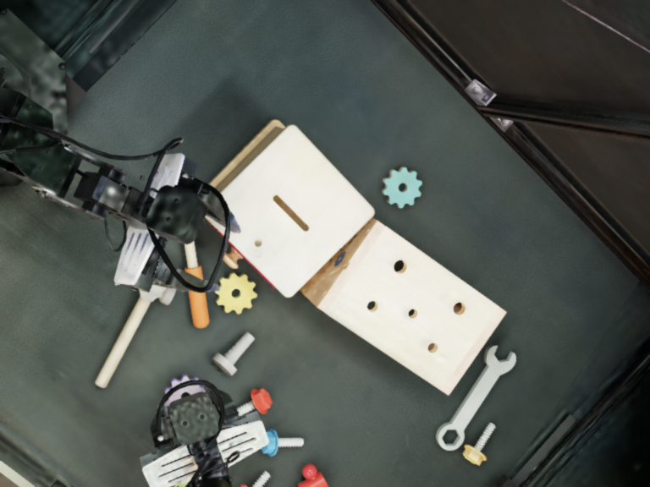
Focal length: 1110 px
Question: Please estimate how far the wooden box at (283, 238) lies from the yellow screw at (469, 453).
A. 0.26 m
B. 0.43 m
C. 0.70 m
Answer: B. 0.43 m

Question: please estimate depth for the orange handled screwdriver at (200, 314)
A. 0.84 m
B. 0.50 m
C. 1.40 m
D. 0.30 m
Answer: C. 1.40 m

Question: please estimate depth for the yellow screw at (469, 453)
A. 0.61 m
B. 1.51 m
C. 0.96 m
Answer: B. 1.51 m

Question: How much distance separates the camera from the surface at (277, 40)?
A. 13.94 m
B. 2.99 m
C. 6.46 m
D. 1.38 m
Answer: D. 1.38 m

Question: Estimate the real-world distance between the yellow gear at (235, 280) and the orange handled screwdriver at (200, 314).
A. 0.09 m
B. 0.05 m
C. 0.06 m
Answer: C. 0.06 m

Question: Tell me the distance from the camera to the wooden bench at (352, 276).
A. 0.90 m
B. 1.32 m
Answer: B. 1.32 m

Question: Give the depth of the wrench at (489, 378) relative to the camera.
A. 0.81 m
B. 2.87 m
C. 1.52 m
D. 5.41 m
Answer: C. 1.52 m

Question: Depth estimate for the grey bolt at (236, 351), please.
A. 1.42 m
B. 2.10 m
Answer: A. 1.42 m

